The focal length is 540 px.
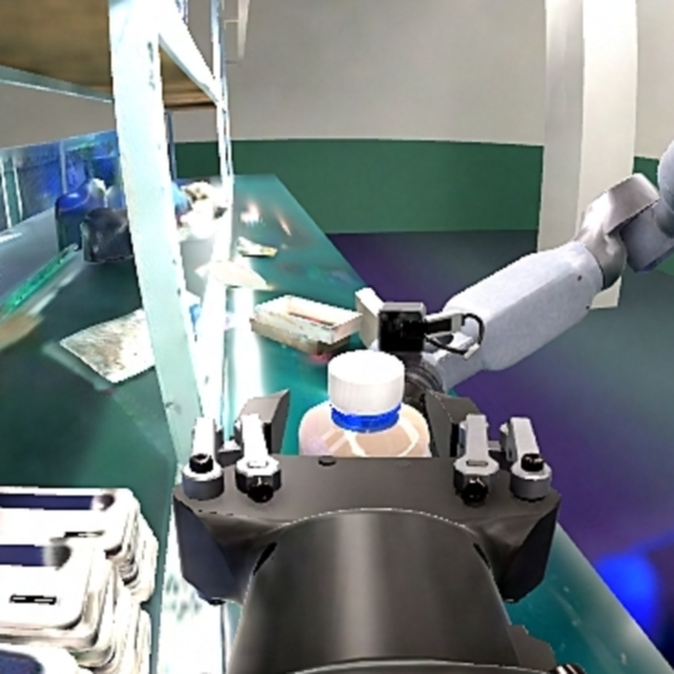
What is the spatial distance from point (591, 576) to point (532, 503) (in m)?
0.373

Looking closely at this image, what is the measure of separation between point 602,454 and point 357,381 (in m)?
1.902

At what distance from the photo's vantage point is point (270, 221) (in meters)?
1.987

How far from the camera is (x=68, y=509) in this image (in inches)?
15.44

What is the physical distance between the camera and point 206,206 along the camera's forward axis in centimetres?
207.4

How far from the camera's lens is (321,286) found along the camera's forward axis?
3.909 ft

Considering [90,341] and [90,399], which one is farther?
[90,341]

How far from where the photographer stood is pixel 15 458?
0.552 meters

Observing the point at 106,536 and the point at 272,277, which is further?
the point at 272,277

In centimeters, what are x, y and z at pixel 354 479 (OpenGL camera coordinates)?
(0.4, -3.6, -13.1)

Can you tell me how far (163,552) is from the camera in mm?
437

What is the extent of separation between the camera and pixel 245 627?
0.075m

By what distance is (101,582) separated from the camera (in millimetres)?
302

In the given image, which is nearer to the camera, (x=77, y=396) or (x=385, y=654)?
(x=385, y=654)

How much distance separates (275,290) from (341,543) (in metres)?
1.098

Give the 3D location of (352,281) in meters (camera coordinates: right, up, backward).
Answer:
(0.036, 0.128, -1.233)

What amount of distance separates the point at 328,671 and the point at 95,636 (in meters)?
0.303
